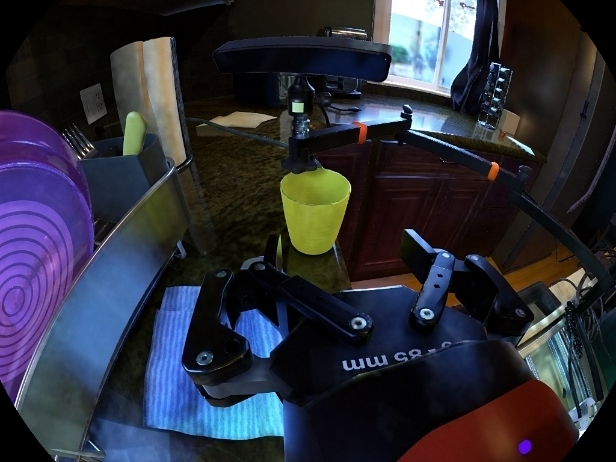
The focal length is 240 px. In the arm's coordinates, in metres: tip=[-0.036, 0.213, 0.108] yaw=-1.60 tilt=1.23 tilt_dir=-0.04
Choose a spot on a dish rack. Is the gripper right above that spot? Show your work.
Dish rack: at (153, 242)
Spot straight below the gripper: (328, 303)
Gap right in the image: about -0.167 m
Gap up in the image: about 0.018 m
Image right, in the arm's axes = (cos(yaw), sin(yaw)) = (cos(-1.60), sin(-1.60)) = (-0.029, -1.000)
Image up, in the arm's axes = (-sin(yaw), cos(yaw)) = (1.000, -0.029)
Move = gap right * image right + gap up * image up = -0.167 * (-0.029, -1.000) + 0.018 * (1.000, -0.029) = (0.023, 0.166) m
Goal = tip + move = (-0.036, 0.213) + (0.023, 0.166) = (-0.013, 0.379) m
Length of the move = sqrt(0.023^2 + 0.166^2) = 0.168 m
Lined up (within 0.02 m)? 0.168 >= 0.02, so no
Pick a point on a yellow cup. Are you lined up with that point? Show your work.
Yellow cup: at (305, 201)
Spot straight below the gripper: (328, 303)
Gap right in the image: about -0.018 m
Gap up in the image: about 0.125 m
Image right, in the arm's axes = (cos(yaw), sin(yaw)) = (cos(-1.60), sin(-1.60)) = (-0.029, -1.000)
Image up, in the arm's axes = (-sin(yaw), cos(yaw)) = (1.000, -0.029)
Move = gap right * image right + gap up * image up = -0.018 * (-0.029, -1.000) + 0.125 * (1.000, -0.029) = (0.126, 0.014) m
Goal = tip + move = (-0.036, 0.213) + (0.126, 0.014) = (0.090, 0.227) m
Length of the move = sqrt(0.126^2 + 0.014^2) = 0.127 m
Lined up (within 0.02 m)? 0.127 >= 0.02, so no
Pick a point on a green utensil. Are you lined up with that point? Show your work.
Green utensil: at (133, 132)
Spot straight below the gripper: (328, 303)
Gap right in the image: about -0.162 m
Gap up in the image: about 0.045 m
Image right, in the arm's axes = (cos(yaw), sin(yaw)) = (cos(-1.60), sin(-1.60)) = (-0.029, -1.000)
Image up, in the arm's axes = (-sin(yaw), cos(yaw)) = (1.000, -0.029)
Move = gap right * image right + gap up * image up = -0.162 * (-0.029, -1.000) + 0.045 * (1.000, -0.029) = (0.050, 0.161) m
Goal = tip + move = (-0.036, 0.213) + (0.050, 0.161) = (0.014, 0.374) m
Length of the move = sqrt(0.050^2 + 0.161^2) = 0.169 m
Lined up (within 0.02 m)? 0.169 >= 0.02, so no
